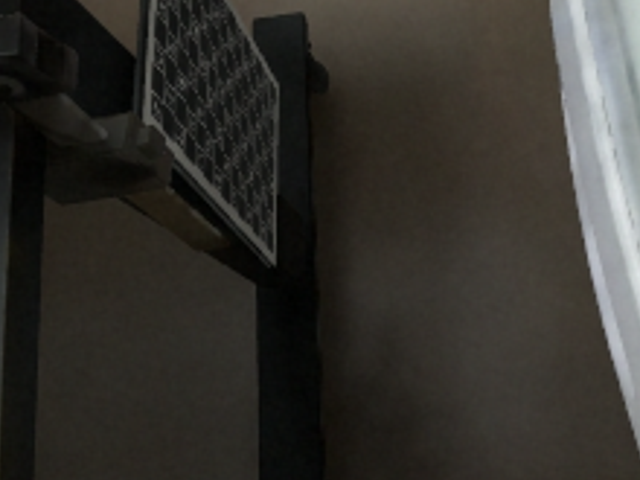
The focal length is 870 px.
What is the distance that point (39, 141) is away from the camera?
35.1 cm

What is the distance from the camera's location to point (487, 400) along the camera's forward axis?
1003mm

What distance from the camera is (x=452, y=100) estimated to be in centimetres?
110.9

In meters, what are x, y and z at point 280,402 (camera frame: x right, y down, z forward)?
(-0.039, 0.178, 0.973)

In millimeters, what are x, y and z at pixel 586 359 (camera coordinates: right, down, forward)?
(310, 140, 984)

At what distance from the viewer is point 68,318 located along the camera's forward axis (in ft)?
3.831

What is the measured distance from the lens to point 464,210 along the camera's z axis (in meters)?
1.068

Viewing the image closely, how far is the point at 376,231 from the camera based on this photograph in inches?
42.95

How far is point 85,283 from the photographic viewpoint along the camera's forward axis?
1.174m

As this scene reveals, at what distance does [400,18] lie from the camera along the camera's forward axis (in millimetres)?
1158

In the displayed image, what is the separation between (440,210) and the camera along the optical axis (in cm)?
107.6

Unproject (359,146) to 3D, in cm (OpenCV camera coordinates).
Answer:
(5.3, -11.9, 112.6)
